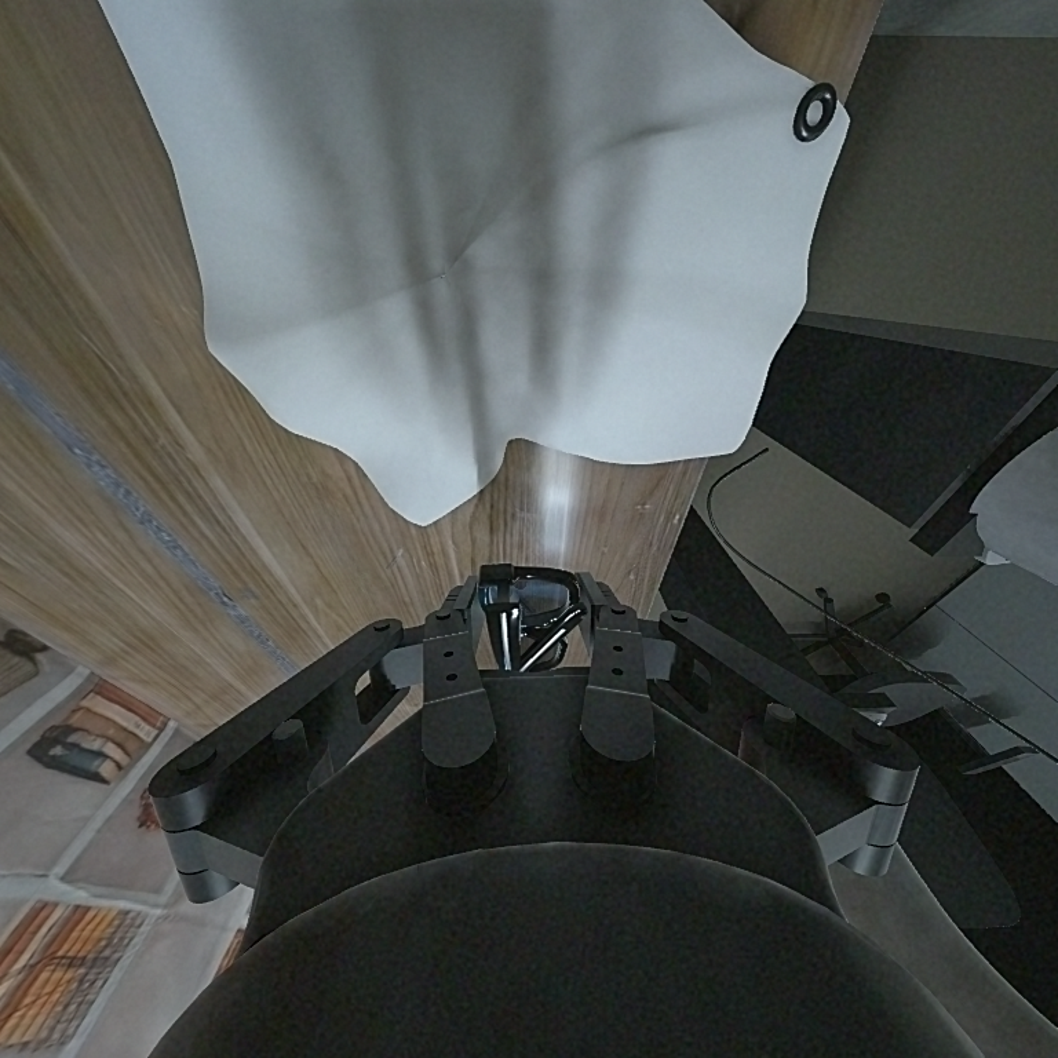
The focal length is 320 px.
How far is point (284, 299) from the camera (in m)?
0.162
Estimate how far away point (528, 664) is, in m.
0.127
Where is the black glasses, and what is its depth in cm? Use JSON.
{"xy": [557, 598], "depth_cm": 14.5}
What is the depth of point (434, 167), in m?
0.128
